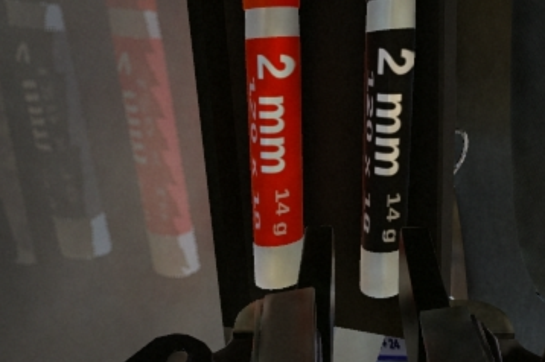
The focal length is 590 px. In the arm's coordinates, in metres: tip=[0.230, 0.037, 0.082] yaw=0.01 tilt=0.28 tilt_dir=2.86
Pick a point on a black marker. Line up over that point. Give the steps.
Black marker: at (387, 122)
Spot straight below the gripper: (390, 212)
Error right in the picture ≈ -0.002 m
Error up in the picture ≈ 0.028 m
Picture right, in the arm's axes = (cos(yaw), sin(yaw)) = (cos(0.01), sin(0.01)) = (1.000, 0.010)
Picture up, in the arm's axes = (-sin(yaw), cos(yaw)) = (-0.010, 1.000)
Move = error right × picture right + error up × picture up = -0.002 × (1.000, 0.010) + 0.028 × (-0.010, 1.000) = (-0.002, 0.028) m
Target = tip + move = (0.230, 0.037) + (-0.002, 0.028) = (0.228, 0.065) m
Length of the move = √((-0.002)² + 0.028²) = 0.028 m
Lined up before the move (within 0.02 m)? 0.028 ≥ 0.02, so no
